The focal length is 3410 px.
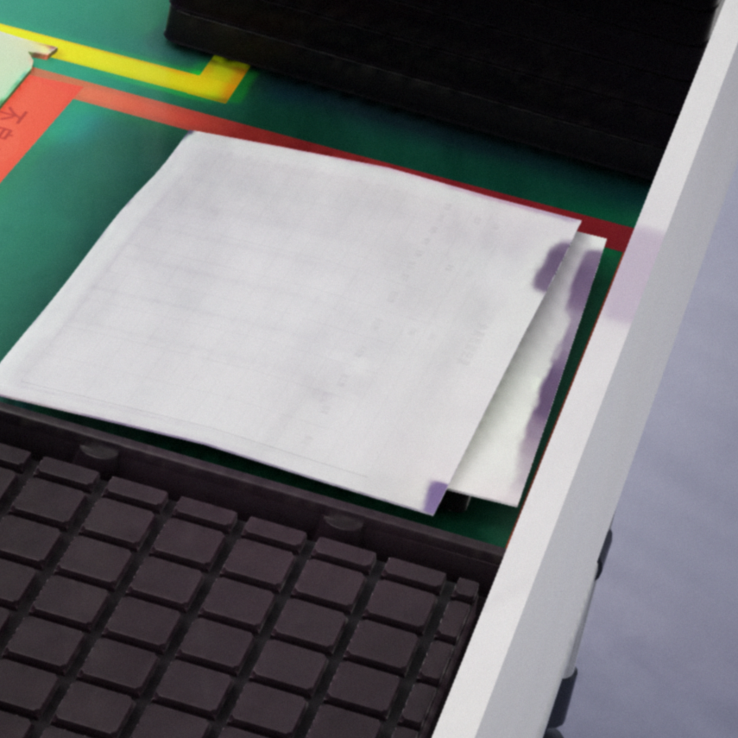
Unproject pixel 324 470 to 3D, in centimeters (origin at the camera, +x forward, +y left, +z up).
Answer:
(148.4, 1.9, -4.4)

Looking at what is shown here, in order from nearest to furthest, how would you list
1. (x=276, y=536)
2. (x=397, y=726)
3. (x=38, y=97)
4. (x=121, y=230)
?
1. (x=397, y=726)
2. (x=276, y=536)
3. (x=121, y=230)
4. (x=38, y=97)

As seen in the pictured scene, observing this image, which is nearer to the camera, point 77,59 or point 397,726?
point 397,726

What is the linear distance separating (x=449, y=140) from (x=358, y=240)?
18.6cm

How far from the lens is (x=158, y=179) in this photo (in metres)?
1.70

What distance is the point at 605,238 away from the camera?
1726 millimetres

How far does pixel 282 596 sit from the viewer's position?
141.3 cm

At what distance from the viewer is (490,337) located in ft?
5.27

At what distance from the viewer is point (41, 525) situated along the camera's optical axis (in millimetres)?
1418

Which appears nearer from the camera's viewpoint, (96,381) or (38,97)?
(96,381)

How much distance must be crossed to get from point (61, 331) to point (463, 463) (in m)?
0.20

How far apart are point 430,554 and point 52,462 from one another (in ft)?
0.55

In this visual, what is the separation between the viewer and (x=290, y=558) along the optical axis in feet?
4.69

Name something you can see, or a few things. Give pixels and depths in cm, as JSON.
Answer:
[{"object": "white sheets", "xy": [368, 326], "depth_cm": 159.6}]

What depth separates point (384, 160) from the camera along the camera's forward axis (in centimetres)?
180.0

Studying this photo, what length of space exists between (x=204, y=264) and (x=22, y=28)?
29.2 cm

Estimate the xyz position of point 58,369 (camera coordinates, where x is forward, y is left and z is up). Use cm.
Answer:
(152.5, 13.9, 0.0)

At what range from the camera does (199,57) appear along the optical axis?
186.6 cm
